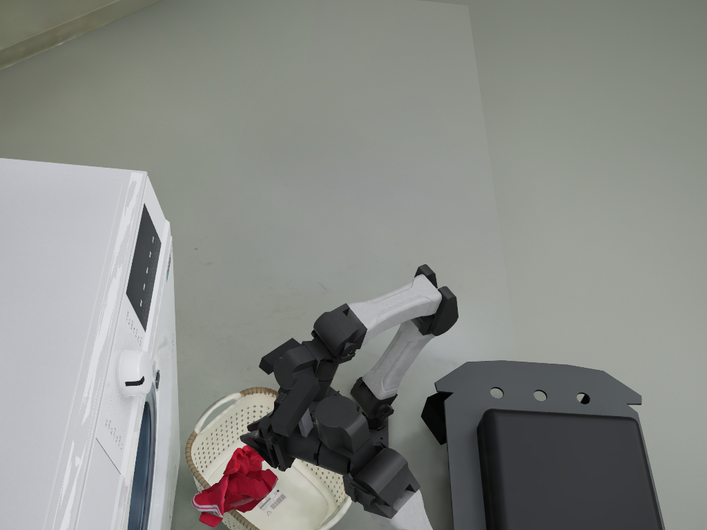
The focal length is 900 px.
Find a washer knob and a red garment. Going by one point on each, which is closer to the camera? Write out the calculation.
Washer knob: at (130, 369), depth ~ 104.9 cm
Red garment: at (248, 488), depth ~ 142.5 cm
Depths: 104.9 < 142.5
Closer to the camera: washer knob
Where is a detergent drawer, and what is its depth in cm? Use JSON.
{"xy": [95, 505], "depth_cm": 95.9}
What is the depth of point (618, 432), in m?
1.709
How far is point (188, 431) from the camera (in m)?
1.923
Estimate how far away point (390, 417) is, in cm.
200.5
